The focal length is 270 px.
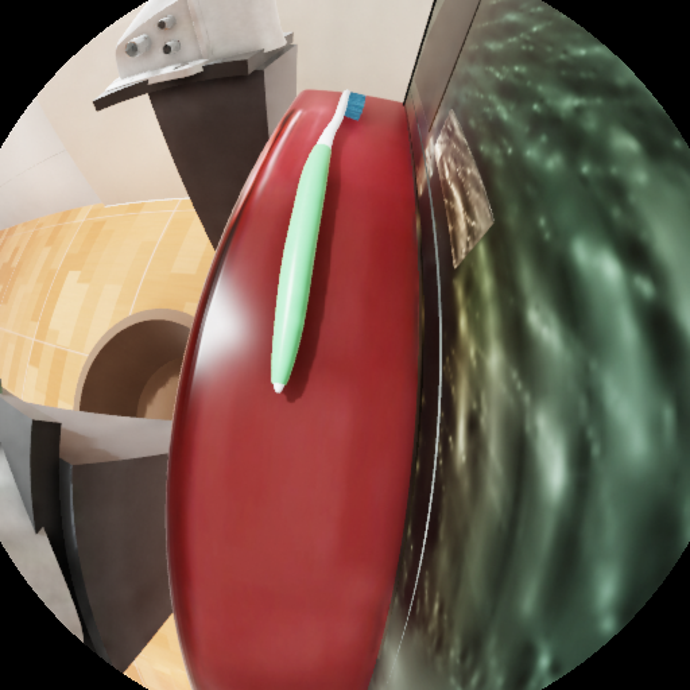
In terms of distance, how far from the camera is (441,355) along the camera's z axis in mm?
70

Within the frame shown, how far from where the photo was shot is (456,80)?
58 millimetres

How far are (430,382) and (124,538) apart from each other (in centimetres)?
16.9

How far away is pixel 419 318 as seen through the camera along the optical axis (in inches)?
3.54

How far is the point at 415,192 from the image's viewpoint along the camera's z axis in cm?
10.6

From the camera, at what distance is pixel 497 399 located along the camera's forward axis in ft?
0.14

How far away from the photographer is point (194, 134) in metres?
0.22

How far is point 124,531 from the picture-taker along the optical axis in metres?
0.09

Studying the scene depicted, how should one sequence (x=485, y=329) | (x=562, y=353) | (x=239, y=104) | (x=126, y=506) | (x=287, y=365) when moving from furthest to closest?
(x=239, y=104), (x=126, y=506), (x=287, y=365), (x=485, y=329), (x=562, y=353)

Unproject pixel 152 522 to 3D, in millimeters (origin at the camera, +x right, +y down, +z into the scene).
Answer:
(-121, 111, 116)

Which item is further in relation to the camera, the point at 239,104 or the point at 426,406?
the point at 239,104

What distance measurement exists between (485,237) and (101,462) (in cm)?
16.4

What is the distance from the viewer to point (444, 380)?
67mm

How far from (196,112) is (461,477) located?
368 millimetres

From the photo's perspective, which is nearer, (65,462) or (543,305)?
(543,305)

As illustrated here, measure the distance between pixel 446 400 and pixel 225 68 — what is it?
304 mm

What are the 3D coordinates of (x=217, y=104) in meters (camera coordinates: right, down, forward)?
(-0.134, -0.254, 0.186)

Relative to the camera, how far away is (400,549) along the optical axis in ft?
0.22

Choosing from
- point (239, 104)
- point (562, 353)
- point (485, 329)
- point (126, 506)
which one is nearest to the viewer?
point (562, 353)

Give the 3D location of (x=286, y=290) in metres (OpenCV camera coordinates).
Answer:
(-0.017, -0.016, 0.076)

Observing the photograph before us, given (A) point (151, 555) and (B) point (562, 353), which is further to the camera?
(A) point (151, 555)

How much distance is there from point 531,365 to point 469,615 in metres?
0.05

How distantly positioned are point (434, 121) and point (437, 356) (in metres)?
0.10
